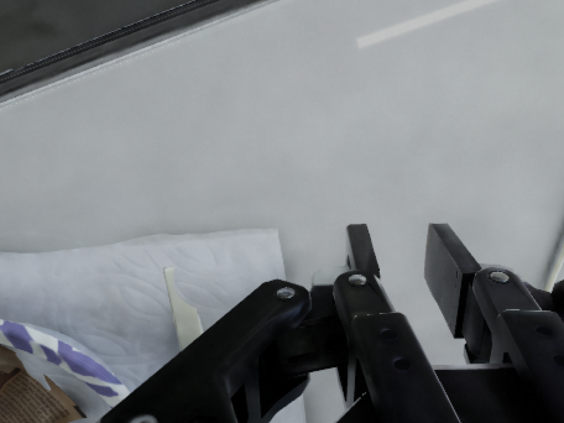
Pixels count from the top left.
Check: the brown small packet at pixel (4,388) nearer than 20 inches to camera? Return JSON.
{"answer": true}
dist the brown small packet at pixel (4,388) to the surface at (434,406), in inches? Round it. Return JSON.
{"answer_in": 10}
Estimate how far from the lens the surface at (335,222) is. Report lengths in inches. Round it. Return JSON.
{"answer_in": 9}
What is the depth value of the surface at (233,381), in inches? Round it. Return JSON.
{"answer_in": 4}
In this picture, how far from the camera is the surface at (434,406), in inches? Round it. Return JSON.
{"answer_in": 3}
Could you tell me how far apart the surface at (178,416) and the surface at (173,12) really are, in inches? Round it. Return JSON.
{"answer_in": 8}
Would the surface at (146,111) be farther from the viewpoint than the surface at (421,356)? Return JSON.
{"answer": true}
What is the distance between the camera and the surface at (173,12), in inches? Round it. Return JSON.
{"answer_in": 9}
